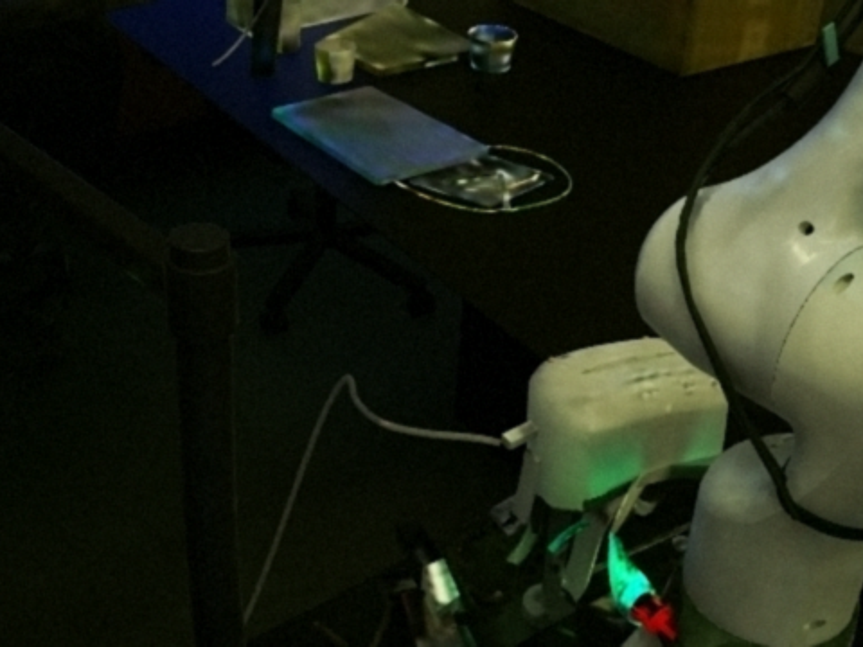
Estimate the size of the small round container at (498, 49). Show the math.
Actual size ~ 8.1 cm
Edge pixels: (469, 48), (514, 48)
Apparent size = 514 - 469 = 45 px
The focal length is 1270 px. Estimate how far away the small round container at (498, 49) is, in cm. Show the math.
Distance = focal length * actual size / apparent size = 1270 * 8.1 / 45 = 228.6 cm
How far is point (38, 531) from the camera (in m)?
2.27
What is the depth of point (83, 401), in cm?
259.9
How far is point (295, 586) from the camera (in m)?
2.20
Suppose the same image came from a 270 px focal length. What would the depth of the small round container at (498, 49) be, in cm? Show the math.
Distance = focal length * actual size / apparent size = 270 * 8.1 / 45 = 48.6 cm
